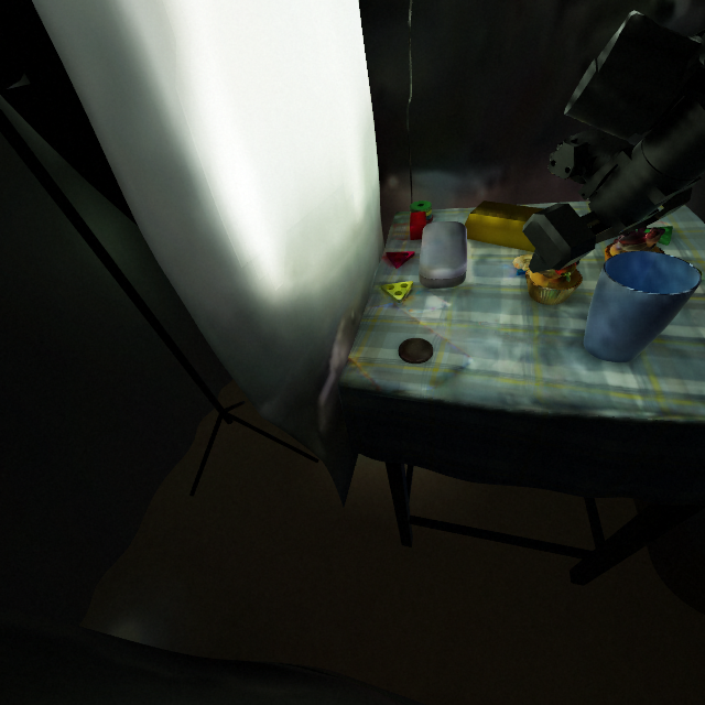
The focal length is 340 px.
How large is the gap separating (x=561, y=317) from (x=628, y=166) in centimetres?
18.9

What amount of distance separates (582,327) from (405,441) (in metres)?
0.27

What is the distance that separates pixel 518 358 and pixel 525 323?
0.07 m

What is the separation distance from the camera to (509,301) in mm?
489

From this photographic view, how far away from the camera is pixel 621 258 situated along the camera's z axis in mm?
360

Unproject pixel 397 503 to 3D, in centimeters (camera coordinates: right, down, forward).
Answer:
(10.1, 34.2, 76.0)

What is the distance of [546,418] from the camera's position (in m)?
0.36

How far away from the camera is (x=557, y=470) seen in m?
0.43

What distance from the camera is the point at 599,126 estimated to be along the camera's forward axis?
285 millimetres

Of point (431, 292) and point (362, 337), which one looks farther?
point (431, 292)

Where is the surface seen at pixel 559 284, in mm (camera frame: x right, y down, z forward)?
(270, -89, 441)

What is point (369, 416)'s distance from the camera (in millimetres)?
461

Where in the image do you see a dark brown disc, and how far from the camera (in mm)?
(409, 351), 446 mm

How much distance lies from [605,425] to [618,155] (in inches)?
10.36

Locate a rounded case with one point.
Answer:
(437, 242)

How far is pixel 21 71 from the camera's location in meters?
0.50

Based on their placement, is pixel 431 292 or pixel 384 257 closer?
pixel 431 292

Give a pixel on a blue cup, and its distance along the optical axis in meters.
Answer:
(650,291), 0.370 meters

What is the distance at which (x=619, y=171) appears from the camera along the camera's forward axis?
319 mm
